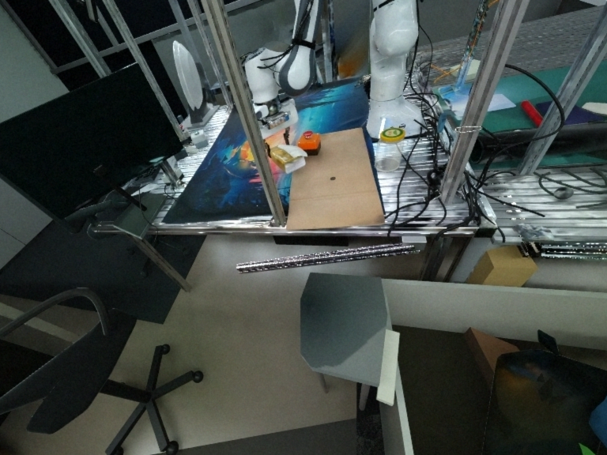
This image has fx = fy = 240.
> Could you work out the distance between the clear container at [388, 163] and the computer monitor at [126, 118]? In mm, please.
910mm
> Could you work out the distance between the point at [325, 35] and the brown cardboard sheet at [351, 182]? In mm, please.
1256mm
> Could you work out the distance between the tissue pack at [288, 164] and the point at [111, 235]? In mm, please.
1277mm
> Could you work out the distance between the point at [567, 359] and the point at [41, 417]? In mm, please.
1506mm
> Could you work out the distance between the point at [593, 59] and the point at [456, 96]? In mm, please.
640mm
